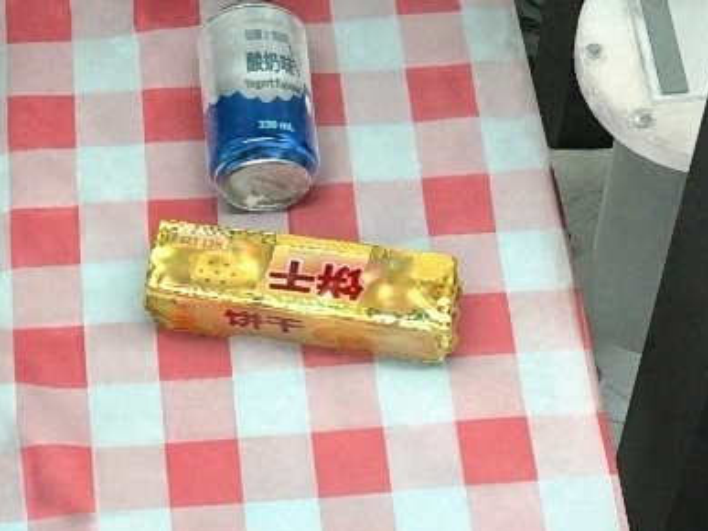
the yellow snack package at x=231, y=292 maximum length (metres) = 0.18
the yellow snack package at x=231, y=292 depth (metres) = 1.22
the yellow snack package at x=231, y=292 width (metres) = 0.06
